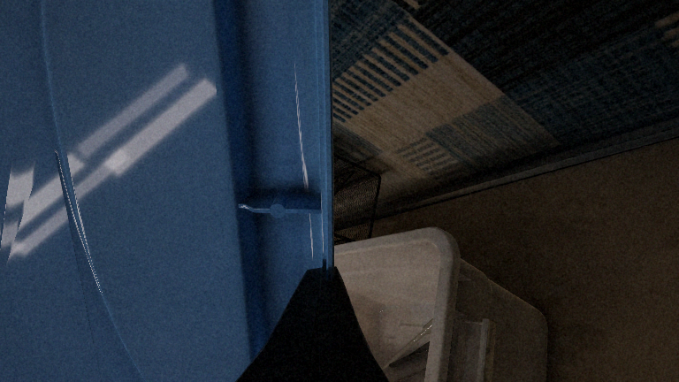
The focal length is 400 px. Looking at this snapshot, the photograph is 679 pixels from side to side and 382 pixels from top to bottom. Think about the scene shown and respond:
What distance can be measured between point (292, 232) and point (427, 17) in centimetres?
34.2

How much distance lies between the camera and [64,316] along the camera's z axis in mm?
115

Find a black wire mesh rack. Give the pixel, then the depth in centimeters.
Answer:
[357, 165], 60.6 centimeters

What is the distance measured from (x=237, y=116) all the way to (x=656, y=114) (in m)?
0.476

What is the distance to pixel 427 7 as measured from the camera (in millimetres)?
374

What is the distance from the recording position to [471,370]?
29.1 cm

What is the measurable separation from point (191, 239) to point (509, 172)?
545 mm

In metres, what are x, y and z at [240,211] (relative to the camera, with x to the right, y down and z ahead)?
(-0.024, 0.005, 0.099)

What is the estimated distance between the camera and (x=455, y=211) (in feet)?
1.905

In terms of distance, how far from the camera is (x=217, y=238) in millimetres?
100

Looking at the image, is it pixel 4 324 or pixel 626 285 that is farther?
pixel 626 285

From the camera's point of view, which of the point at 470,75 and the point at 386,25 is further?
the point at 470,75

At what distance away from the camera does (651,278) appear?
0.347 meters

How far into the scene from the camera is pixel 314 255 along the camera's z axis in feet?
0.354

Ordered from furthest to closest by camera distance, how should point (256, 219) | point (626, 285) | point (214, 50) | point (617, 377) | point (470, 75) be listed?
1. point (470, 75)
2. point (626, 285)
3. point (617, 377)
4. point (256, 219)
5. point (214, 50)

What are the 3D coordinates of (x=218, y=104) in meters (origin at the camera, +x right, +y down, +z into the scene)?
(-0.026, -0.019, 0.088)

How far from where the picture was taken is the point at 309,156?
0.321ft

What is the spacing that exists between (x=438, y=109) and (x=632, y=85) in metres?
0.195
